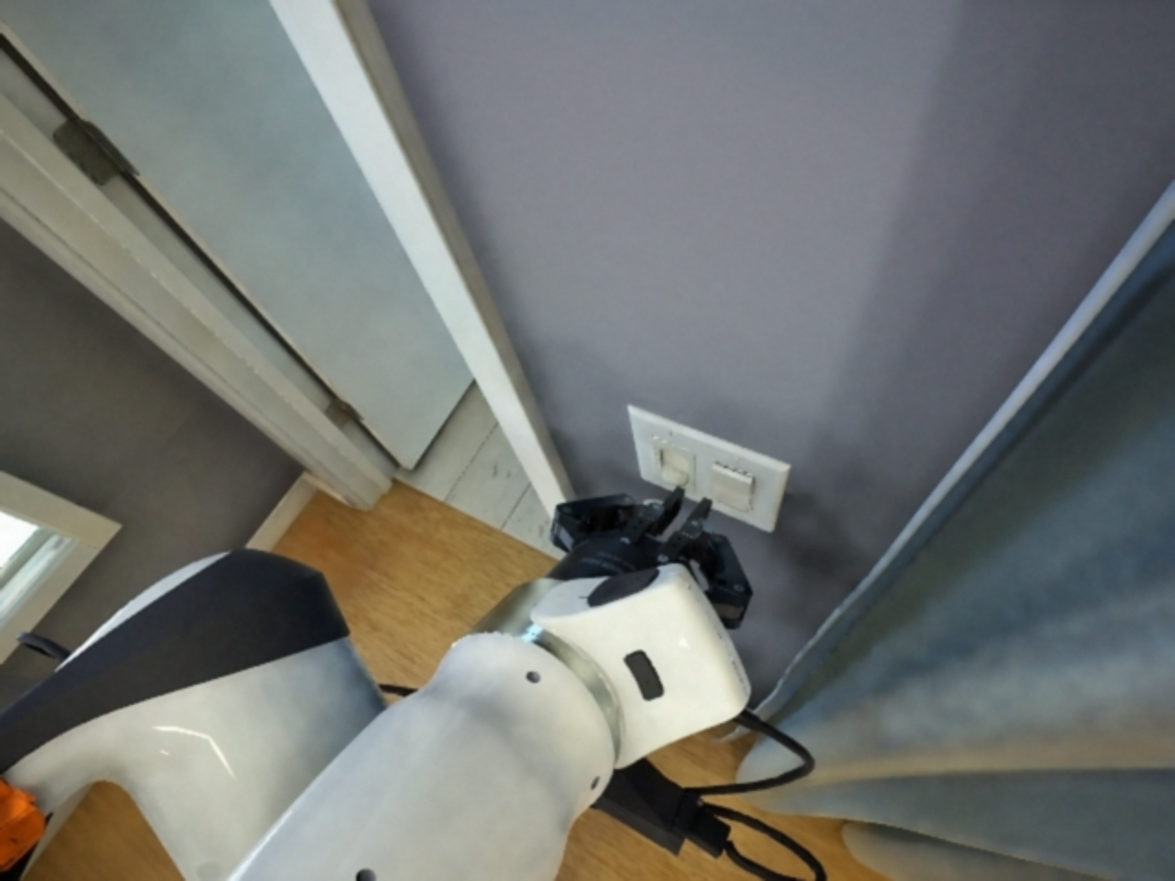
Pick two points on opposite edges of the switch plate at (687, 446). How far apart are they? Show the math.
Actual size ≈ 11.3 cm
Edge pixels: (635, 444), (781, 499)
Size in pixels = √((781 − 635)² + (499 − 444)²) = 156 px
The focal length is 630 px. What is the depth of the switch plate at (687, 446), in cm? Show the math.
Distance from the camera = focal length × actual size / size in pixels = 630 × 11.3 / 156 = 45.6 cm
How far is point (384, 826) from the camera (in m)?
0.18
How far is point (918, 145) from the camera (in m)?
0.20
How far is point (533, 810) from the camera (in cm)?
21.0
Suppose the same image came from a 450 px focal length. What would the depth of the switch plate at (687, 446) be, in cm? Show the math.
Distance from the camera = focal length × actual size / size in pixels = 450 × 11.3 / 156 = 32.6 cm
